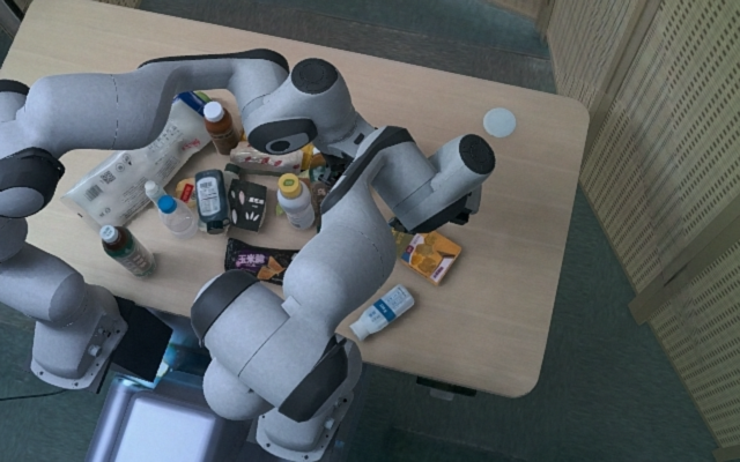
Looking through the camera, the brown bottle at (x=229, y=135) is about 1.78 m away.
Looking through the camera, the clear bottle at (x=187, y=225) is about 1.75 m away.
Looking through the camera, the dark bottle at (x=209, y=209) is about 1.74 m away.
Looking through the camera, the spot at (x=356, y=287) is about 1.02 m away.
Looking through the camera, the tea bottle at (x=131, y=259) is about 1.67 m away.
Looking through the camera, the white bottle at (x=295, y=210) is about 1.68 m away.
